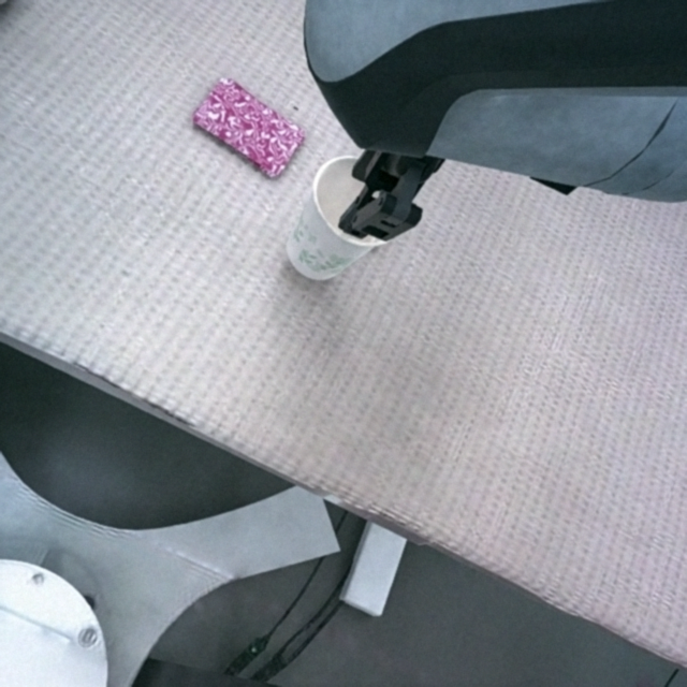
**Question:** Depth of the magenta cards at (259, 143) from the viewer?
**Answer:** 679 millimeters

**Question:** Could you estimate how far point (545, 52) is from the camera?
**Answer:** 176 millimeters

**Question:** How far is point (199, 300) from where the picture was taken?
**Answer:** 620 millimeters

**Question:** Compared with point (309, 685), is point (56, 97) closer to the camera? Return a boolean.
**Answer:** True

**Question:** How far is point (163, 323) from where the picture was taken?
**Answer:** 603 millimeters

